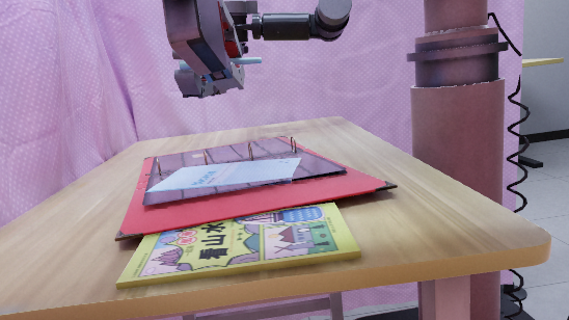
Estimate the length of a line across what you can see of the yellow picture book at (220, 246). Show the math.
Actual size ≈ 20.9 cm
Edges: (131, 258), (348, 229)
Size in pixels = √((348 − 131)² + (258 − 229)²) = 219 px
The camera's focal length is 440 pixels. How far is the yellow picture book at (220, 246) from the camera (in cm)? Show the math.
Depth = focal length × actual size ÷ size in pixels = 440 × 20.9 ÷ 219 = 42.0 cm
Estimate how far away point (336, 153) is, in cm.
80.4
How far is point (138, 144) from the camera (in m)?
1.212
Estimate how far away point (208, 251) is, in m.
0.416
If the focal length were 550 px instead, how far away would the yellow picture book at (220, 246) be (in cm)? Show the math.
Depth = focal length × actual size ÷ size in pixels = 550 × 20.9 ÷ 219 = 52.5 cm
